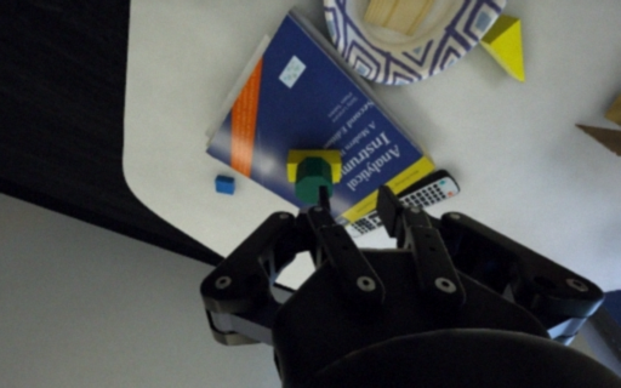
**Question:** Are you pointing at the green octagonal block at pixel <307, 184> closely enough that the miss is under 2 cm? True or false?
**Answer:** false

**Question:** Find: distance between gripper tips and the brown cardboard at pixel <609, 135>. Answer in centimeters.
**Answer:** roughly 32.5 cm

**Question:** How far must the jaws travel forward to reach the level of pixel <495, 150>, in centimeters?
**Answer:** roughly 16.6 cm

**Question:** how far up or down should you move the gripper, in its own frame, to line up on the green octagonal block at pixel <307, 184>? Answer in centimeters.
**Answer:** down by 1.6 cm

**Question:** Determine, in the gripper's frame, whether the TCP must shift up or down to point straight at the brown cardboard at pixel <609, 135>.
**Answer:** up

